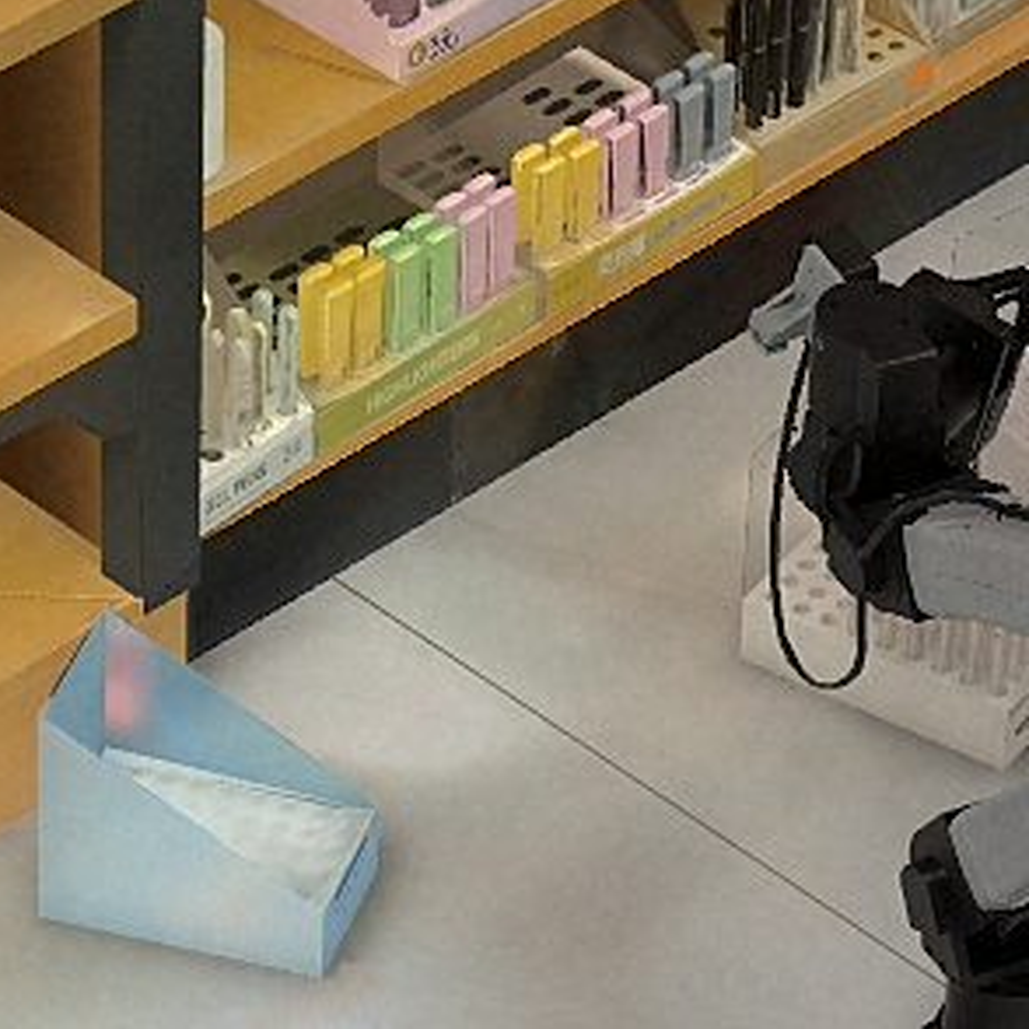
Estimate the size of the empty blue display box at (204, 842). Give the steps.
Physical span ≈ 20.0 cm
Edges: (38, 739), (346, 931)
Span in pixels = √((346 − 38)² + (931 − 739)²) = 363 px
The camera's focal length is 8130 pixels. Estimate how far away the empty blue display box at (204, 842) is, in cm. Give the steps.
Depth = focal length × physical span ÷ span in pixels = 8130 × 20.0 ÷ 363 = 447.9 cm
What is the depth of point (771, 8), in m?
4.66
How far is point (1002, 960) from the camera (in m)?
4.21
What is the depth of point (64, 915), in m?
4.38
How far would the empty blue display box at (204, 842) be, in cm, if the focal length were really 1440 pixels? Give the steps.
Depth = focal length × physical span ÷ span in pixels = 1440 × 20.0 ÷ 363 = 79.3 cm
